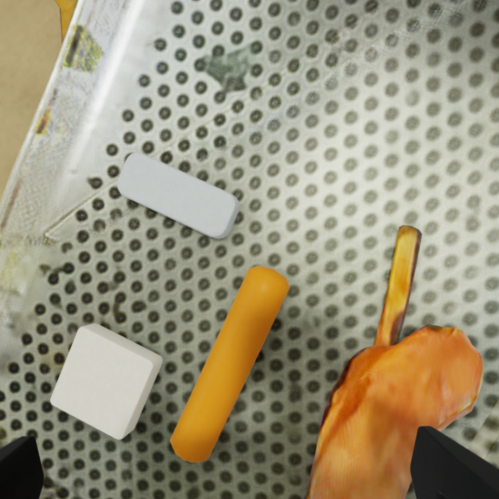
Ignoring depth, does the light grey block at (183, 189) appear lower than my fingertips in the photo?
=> no
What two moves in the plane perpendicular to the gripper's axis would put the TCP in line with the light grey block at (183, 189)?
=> left 2.5 cm, then up 3.3 cm
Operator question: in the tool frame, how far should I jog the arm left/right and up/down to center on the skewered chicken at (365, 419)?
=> right 5.4 cm, then down 5.2 cm
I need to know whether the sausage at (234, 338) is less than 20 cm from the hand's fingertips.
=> yes
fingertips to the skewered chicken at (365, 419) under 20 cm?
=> yes
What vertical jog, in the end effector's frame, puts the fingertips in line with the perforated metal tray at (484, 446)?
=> down 6.9 cm
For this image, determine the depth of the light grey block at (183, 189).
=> 21.8 cm
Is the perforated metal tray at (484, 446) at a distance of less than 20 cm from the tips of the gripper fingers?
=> yes
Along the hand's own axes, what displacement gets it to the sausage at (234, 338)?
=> left 0.2 cm, then down 2.5 cm, then forward 9.5 cm
